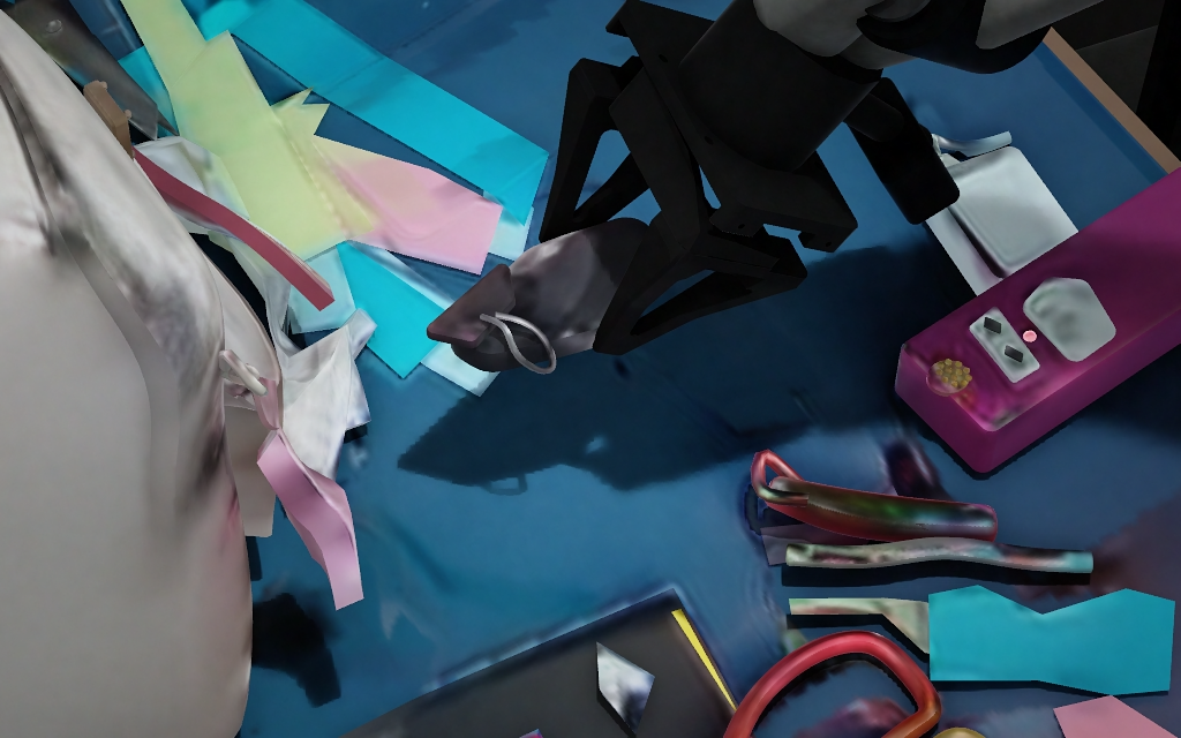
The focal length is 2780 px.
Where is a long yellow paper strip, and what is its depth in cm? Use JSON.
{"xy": [255, 157], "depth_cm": 117.0}
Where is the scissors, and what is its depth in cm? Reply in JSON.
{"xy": [767, 688], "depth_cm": 102.1}
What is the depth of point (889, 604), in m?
1.05
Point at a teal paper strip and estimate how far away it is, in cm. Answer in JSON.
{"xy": [977, 646], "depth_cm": 103.7}
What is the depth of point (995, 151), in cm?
114.5
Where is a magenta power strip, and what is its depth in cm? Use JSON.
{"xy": [1050, 334], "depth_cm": 108.4}
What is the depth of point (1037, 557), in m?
1.05
